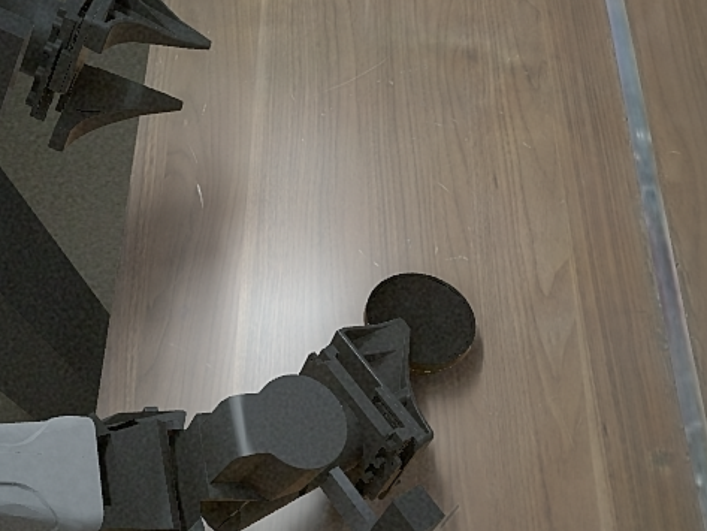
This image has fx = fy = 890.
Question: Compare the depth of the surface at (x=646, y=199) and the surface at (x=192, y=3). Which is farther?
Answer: the surface at (x=192, y=3)

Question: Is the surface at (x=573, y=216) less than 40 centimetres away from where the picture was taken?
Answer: no

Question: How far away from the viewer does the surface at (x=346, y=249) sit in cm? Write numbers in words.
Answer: seventy-seven centimetres

